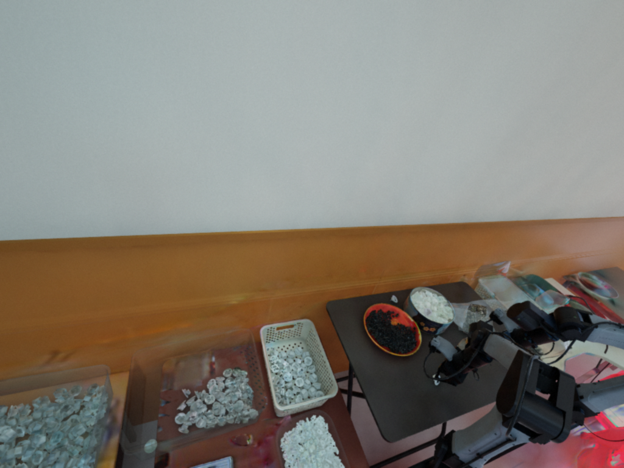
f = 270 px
### Measure pixel (304, 5) to the white perforated plastic basket at (331, 391), straight line. Measure in mm. Number only.
1082

### is the white perforated plastic basket at (331, 391) closer than 600 mm to the camera
Answer yes or no.
no

### Report the depth value at pixel (357, 286). Measure in mm. Number only.
1130

### closest to cam between pixel (304, 5) and the round tin at (437, 329)?
pixel (304, 5)

### Work out how far pixel (533, 177) is from the camera's viewpoint. Measure in mm. Number only.
1055

### What distance separates pixel (593, 22) from the camera, in mm? Number only.
716

